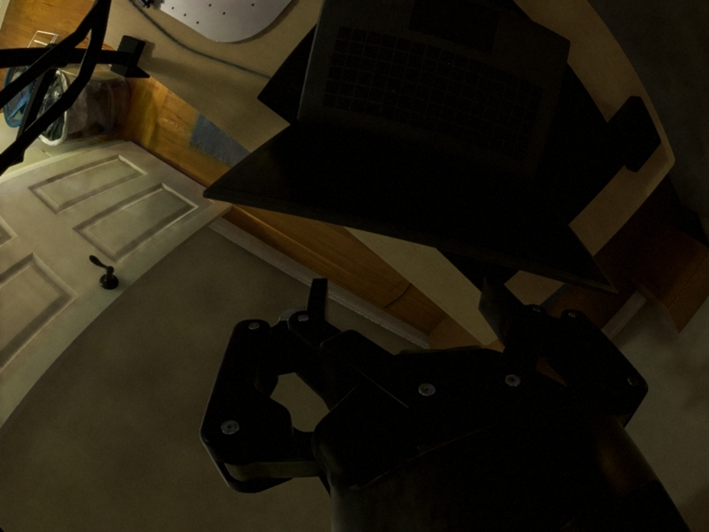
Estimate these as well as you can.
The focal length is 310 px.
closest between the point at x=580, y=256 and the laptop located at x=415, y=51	point at x=580, y=256
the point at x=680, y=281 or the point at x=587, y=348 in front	point at x=587, y=348
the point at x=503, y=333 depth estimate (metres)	0.133
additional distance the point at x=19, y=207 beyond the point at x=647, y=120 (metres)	0.269
